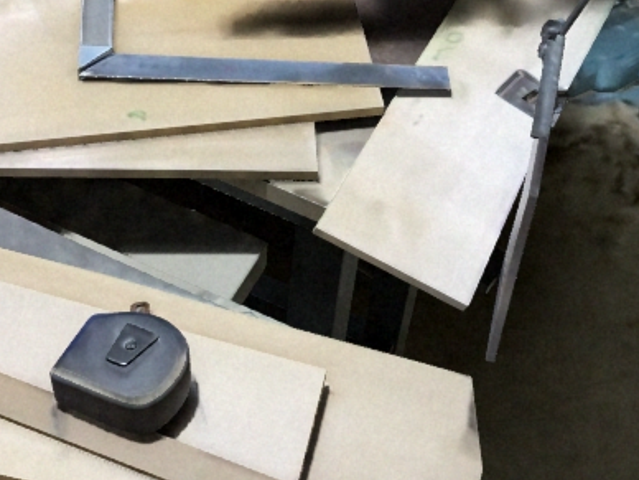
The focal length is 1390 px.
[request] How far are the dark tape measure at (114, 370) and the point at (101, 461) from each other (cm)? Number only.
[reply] 6.6
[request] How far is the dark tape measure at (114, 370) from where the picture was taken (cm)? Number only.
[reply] 97.0
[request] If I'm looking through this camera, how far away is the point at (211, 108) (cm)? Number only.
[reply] 119.0
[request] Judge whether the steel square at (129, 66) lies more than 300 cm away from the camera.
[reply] no
